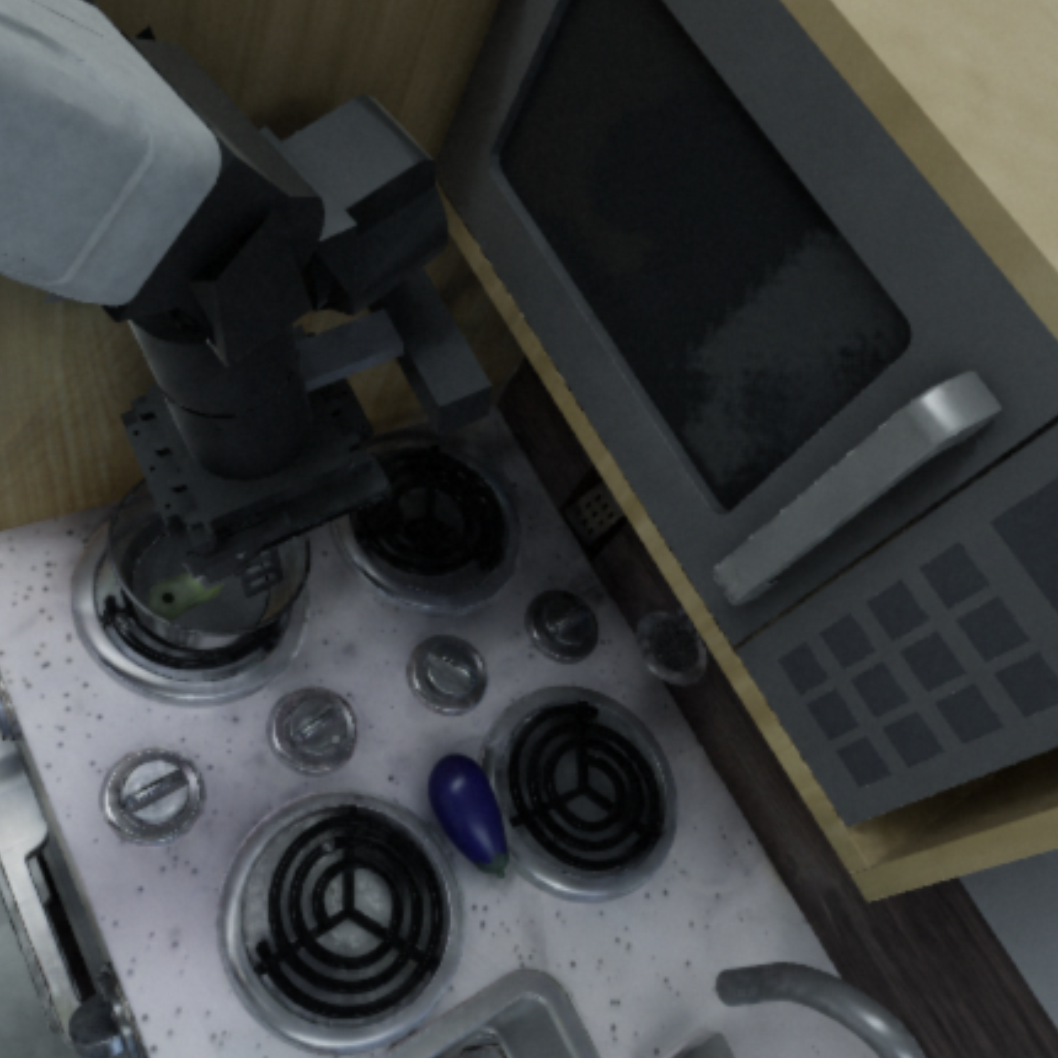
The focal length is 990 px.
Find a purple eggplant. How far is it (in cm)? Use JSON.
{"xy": [473, 818], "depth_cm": 55.0}
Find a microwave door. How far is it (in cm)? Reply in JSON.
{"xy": [700, 313], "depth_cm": 37.3}
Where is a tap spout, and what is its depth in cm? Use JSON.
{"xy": [751, 980], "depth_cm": 45.3}
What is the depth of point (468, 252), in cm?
47.0
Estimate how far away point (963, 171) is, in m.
0.274
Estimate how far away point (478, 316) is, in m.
0.620
